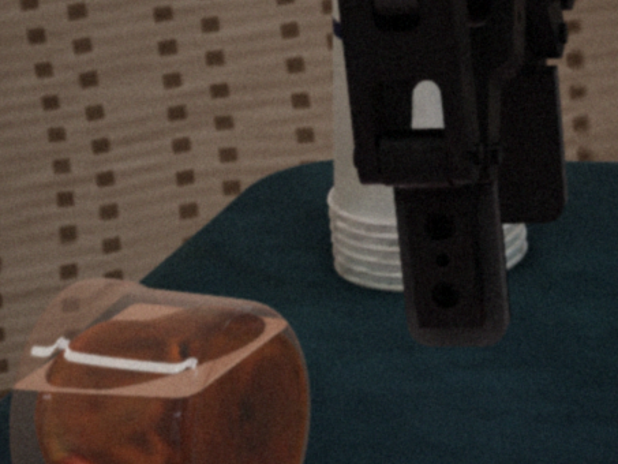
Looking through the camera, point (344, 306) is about 124.4 centimetres away.
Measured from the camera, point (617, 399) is 113.5 centimetres away.
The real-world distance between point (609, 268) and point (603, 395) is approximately 12.1 centimetres.
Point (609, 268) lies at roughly 125.2 centimetres from the camera.
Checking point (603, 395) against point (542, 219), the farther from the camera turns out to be point (603, 395).
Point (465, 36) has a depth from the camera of 68.0 centimetres.
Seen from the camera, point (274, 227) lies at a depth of 133.3 centimetres.
